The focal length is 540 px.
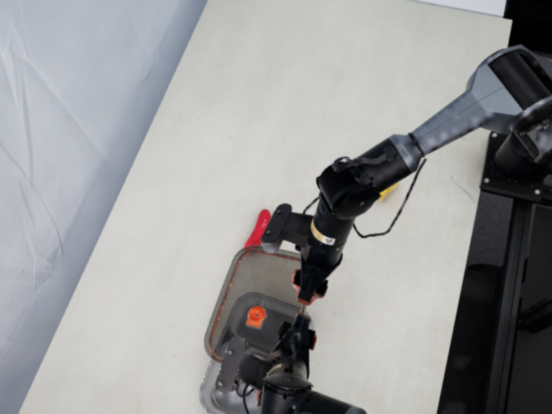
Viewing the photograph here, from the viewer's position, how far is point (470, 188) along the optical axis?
106.7 centimetres

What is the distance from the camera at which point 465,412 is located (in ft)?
4.650

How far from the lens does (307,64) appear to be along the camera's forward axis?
121.3cm

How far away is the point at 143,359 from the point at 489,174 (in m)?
0.743

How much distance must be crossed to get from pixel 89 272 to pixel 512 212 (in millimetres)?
852

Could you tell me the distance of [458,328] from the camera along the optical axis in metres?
1.502

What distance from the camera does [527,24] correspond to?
6.380 feet

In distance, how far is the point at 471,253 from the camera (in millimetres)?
1782

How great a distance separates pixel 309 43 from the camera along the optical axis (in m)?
1.235

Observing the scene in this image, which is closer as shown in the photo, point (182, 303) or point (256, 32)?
point (182, 303)

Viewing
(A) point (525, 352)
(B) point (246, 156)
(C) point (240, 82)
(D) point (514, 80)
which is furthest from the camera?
(C) point (240, 82)

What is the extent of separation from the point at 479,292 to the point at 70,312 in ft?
3.604

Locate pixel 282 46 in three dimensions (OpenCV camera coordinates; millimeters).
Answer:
(14, -369, 1238)

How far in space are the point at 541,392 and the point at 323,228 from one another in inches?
20.32

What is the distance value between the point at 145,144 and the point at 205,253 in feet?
0.942

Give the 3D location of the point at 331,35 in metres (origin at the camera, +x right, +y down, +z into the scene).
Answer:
(0.128, -0.395, 1.239)

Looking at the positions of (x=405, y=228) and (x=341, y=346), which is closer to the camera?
(x=341, y=346)

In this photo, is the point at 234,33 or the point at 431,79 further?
the point at 234,33

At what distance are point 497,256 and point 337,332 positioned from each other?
3.310 ft

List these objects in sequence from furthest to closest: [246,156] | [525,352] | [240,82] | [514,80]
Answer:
[240,82]
[246,156]
[525,352]
[514,80]

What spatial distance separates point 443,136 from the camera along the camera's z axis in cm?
68.0

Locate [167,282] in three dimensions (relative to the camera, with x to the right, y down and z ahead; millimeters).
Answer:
(-210, 146, 1038)

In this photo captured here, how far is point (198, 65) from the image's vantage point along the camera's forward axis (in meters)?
1.235
